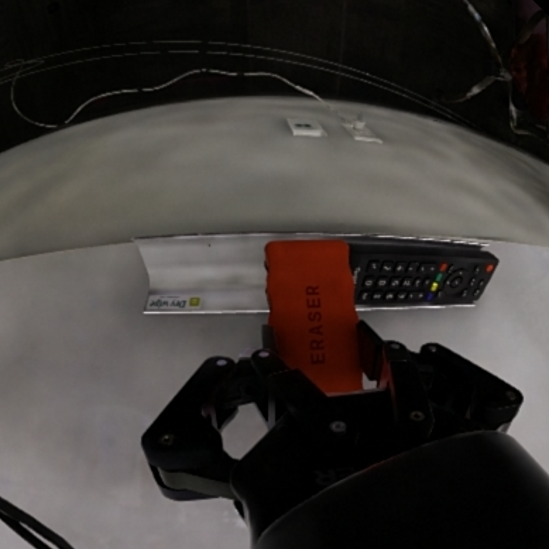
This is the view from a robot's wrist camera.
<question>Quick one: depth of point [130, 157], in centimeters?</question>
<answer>~48.6 cm</answer>
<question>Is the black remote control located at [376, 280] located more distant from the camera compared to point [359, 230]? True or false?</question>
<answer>False</answer>
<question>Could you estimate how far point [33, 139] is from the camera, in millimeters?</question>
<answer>~728 mm</answer>
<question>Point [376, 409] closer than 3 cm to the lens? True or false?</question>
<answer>False</answer>
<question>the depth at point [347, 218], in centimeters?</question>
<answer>~36.0 cm</answer>
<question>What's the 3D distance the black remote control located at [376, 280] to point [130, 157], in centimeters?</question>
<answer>~51.6 cm</answer>
